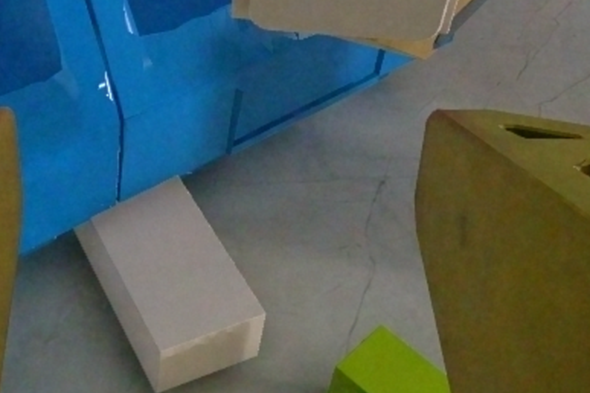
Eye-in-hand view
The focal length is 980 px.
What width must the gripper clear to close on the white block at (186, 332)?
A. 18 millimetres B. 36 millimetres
B.

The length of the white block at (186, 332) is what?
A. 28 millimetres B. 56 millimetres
B.

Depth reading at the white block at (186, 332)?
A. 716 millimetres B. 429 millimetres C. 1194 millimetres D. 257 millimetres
D.

